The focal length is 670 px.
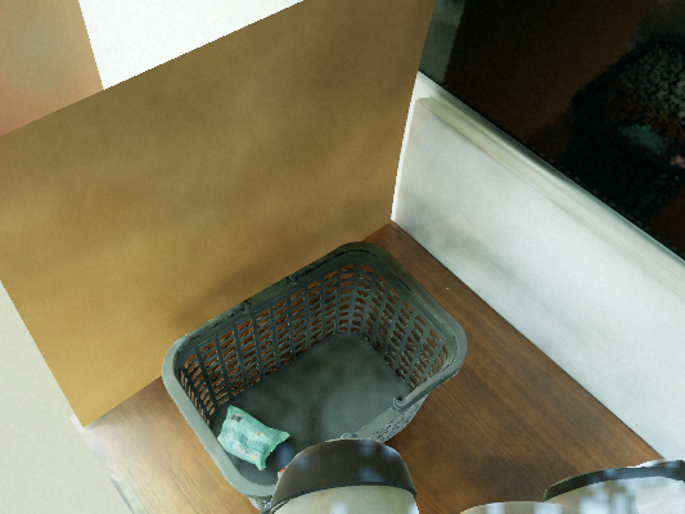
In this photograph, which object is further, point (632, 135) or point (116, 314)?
point (116, 314)

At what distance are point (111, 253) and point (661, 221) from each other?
843 millimetres

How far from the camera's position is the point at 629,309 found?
1.15 meters

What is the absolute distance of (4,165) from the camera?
0.73 meters

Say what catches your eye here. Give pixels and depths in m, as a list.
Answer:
- grey plastic basket (311, 383): 1.288 m
- mint green wipes packet (239, 427): 1.196 m

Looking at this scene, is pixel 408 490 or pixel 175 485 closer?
pixel 408 490

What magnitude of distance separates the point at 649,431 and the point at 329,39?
3.021ft

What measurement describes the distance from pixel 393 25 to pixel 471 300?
2.081 feet

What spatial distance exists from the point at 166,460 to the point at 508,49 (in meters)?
0.93

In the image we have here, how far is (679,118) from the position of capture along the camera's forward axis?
94.4 centimetres

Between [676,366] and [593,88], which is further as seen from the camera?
[676,366]

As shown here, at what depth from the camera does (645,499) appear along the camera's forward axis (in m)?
0.61

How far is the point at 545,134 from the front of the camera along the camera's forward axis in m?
1.14

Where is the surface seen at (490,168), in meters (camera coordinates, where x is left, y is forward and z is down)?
(-0.271, 1.234, -0.162)

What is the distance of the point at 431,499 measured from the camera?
3.930 ft

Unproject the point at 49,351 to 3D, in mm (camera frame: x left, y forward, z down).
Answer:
(460, 1031, 148)

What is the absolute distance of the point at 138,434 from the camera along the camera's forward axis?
1.23 meters

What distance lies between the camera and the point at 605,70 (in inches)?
39.04
